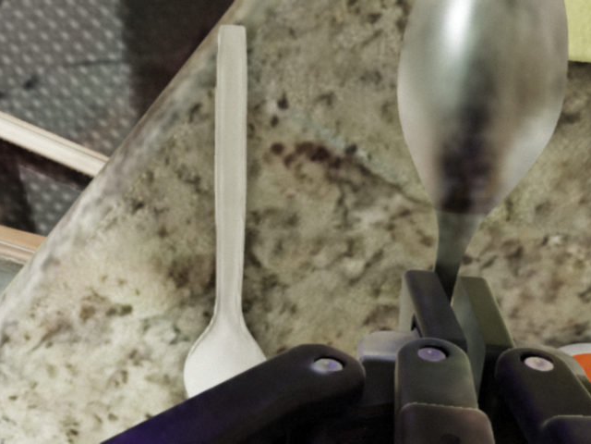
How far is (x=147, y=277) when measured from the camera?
1.020 ft

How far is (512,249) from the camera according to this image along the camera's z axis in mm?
292

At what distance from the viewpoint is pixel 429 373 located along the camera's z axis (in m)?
0.115

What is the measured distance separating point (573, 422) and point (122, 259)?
238 millimetres

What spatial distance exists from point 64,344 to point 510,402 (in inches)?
9.80

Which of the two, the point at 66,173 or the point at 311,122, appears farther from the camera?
the point at 66,173

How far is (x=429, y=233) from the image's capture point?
11.55 inches

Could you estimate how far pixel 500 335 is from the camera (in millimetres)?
136

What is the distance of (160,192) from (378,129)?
9.1cm

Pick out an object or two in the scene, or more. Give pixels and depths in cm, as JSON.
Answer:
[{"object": "metal spoon", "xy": [494, 67], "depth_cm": 13.5}]

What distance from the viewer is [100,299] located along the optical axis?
31.6cm

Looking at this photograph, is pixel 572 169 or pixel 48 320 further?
pixel 48 320

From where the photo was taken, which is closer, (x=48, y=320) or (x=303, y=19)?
(x=303, y=19)

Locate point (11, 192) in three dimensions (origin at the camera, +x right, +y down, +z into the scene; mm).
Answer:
(-512, -53, 1348)

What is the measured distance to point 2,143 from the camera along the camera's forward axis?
132.2cm

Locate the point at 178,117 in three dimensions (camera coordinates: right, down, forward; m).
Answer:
(-0.046, -0.041, 0.290)

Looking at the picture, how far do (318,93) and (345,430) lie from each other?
186 mm

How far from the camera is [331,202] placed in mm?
294
